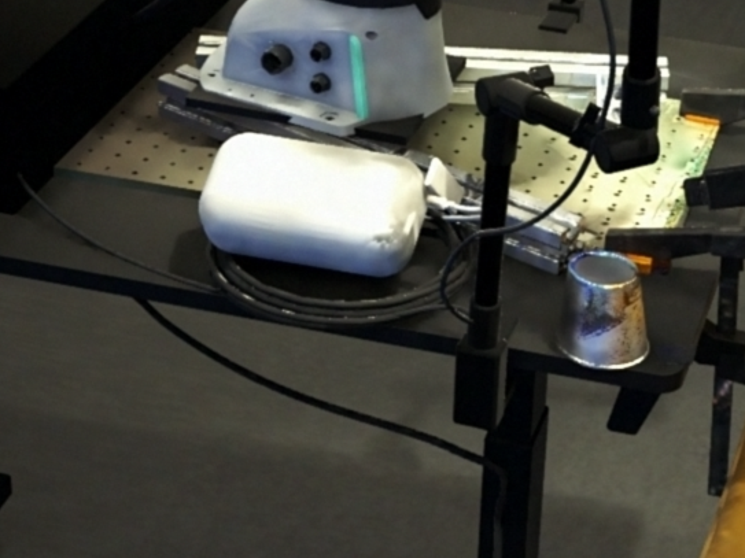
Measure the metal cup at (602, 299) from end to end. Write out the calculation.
Actual size ~ 9.4 cm
Edge pixels: (602, 251), (602, 369)
Size in the image = 369 - 251 = 118 px
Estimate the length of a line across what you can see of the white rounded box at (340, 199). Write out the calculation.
Actual size ~ 9.7 cm
Edge pixels: (331, 268), (348, 148)
Size in the image = sqrt((348 - 331)**2 + (268 - 148)**2) = 121 px
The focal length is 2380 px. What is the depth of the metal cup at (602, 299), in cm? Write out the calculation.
Depth = focal length * actual size / size in the image = 2380 * 9.4 / 118 = 189.6 cm
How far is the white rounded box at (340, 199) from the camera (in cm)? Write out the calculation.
Depth = focal length * actual size / size in the image = 2380 * 9.7 / 121 = 190.8 cm
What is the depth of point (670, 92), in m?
2.252
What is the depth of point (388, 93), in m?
2.043
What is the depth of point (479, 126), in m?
2.156
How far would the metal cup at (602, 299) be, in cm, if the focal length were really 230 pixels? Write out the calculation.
Depth = focal length * actual size / size in the image = 230 * 9.4 / 118 = 18.3 cm
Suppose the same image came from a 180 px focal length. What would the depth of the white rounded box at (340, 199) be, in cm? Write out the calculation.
Depth = focal length * actual size / size in the image = 180 * 9.7 / 121 = 14.4 cm
